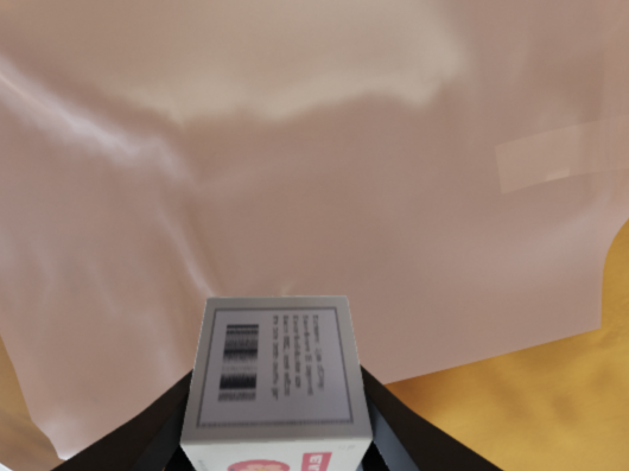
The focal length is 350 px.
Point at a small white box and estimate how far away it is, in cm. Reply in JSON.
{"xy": [273, 364], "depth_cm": 9.2}
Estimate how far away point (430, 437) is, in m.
0.07
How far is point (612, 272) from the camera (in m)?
0.15
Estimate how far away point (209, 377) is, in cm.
8.8
